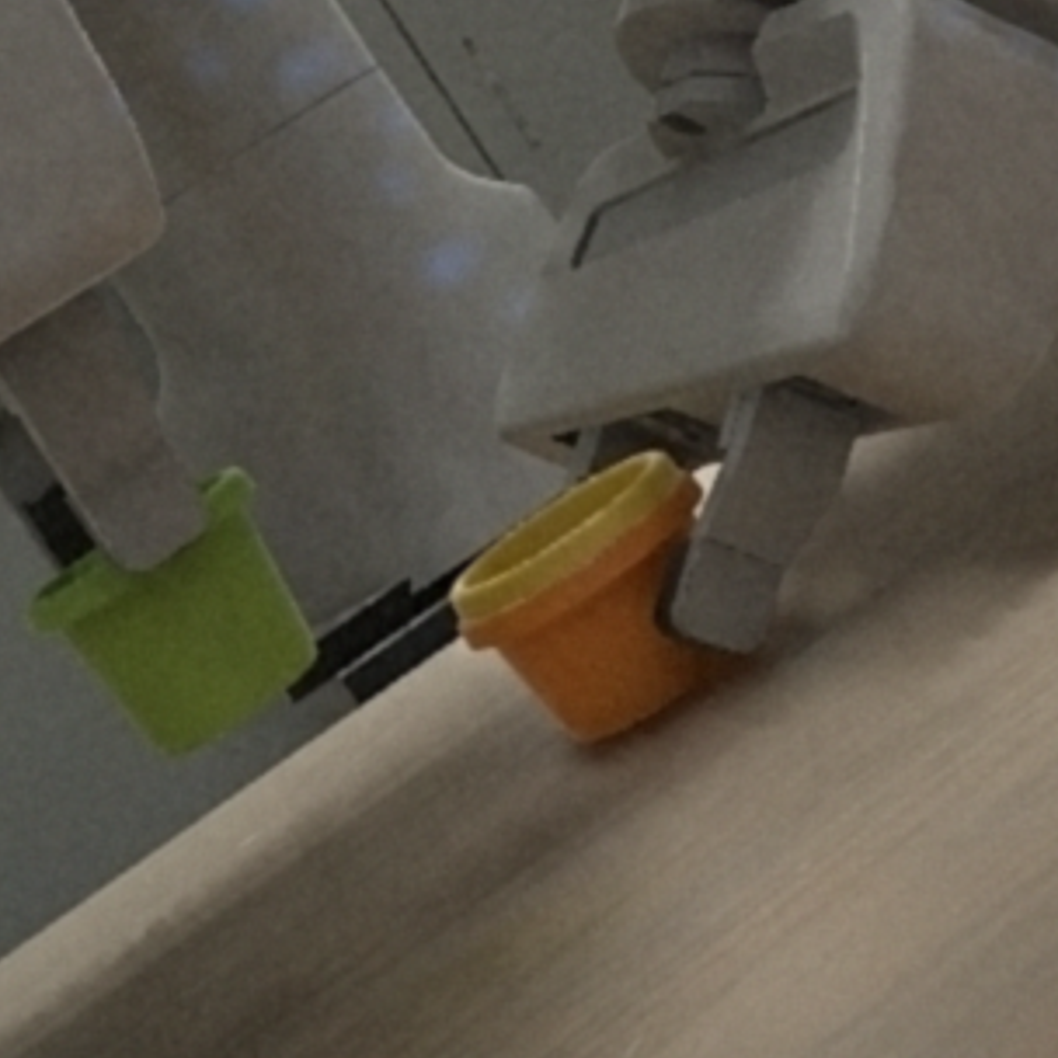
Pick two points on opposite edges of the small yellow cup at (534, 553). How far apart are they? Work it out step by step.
Actual span ≈ 5.1 cm
Opposite edges: (452, 608), (671, 462)
Span in pixels = √((671 − 452)² + (608 − 462)²) = 263 px
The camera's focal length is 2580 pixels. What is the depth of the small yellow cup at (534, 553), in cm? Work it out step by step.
Depth = focal length × actual span / span in pixels = 2580 × 5.1 / 263 = 50.0 cm
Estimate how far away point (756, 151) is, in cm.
51.9
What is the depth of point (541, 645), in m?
0.496
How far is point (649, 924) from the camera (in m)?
0.390
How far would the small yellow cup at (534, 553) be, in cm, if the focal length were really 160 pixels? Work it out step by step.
Depth = focal length × actual span / span in pixels = 160 × 5.1 / 263 = 3.1 cm
